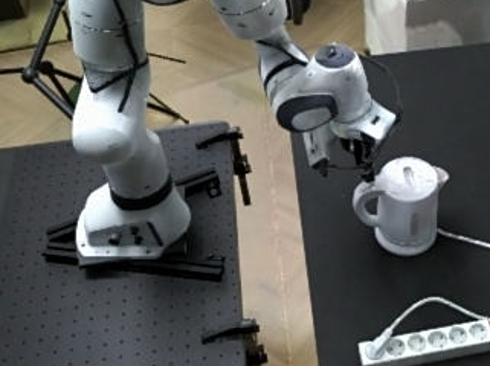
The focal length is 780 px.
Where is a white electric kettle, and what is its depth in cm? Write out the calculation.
Pixel: (405, 202)
Edge pixels: (387, 240), (408, 157)
Span in the image = √((408 - 387)² + (240 - 157)²) = 86 px
True span ≈ 19.0 cm
Distance = focal length · true span / span in the image = 780 · 19.0 / 86 = 172.3 cm
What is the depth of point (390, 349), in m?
1.53
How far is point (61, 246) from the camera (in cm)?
154.9
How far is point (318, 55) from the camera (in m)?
1.39
